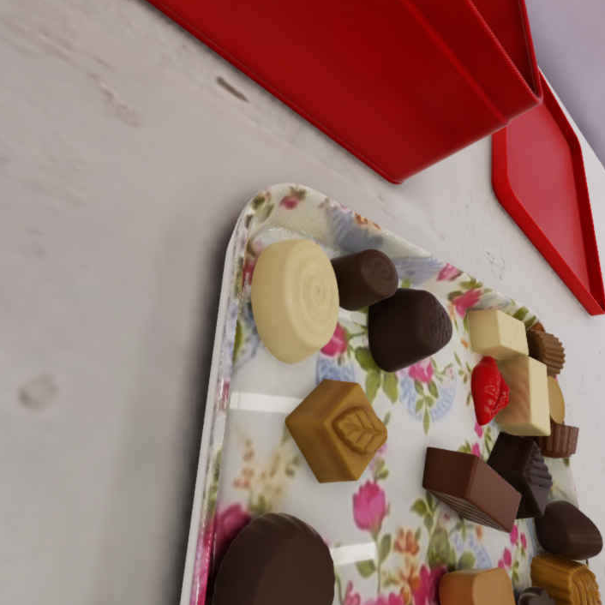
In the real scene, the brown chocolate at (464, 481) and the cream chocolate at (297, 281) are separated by 9.0cm, point to point.
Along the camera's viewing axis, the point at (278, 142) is 14.1cm out.
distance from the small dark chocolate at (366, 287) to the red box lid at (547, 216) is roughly 30.6cm
